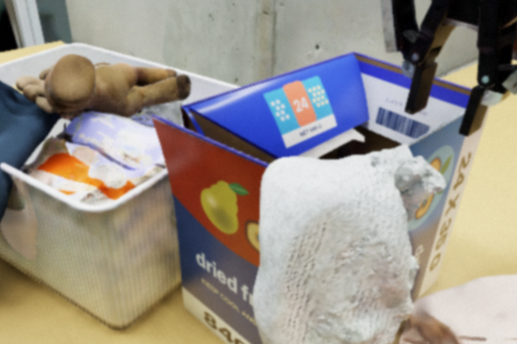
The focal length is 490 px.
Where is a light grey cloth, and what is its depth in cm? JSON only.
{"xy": [350, 236], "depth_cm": 30.5}
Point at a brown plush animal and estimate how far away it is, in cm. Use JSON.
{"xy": [132, 83], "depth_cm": 56.7}
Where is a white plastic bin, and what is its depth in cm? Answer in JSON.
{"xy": [82, 240], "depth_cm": 44.4}
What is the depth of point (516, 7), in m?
0.30
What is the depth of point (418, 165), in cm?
30.5
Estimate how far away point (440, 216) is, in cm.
48.1
